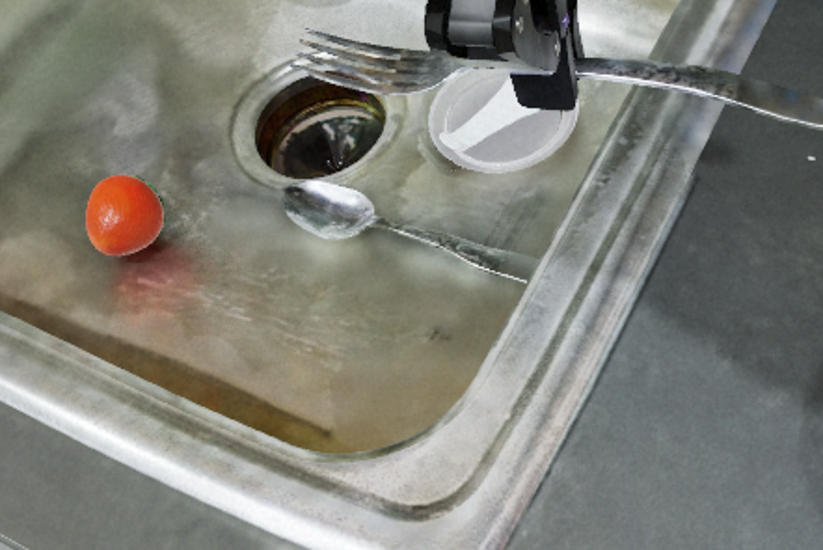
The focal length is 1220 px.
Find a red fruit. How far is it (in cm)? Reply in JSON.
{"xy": [123, 226], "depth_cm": 69.0}
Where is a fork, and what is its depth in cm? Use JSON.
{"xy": [801, 114], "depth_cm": 41.6}
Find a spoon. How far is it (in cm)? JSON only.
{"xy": [328, 215], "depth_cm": 71.2}
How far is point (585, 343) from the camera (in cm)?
48.2
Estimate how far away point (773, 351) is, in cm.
47.0
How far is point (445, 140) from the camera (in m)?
0.713
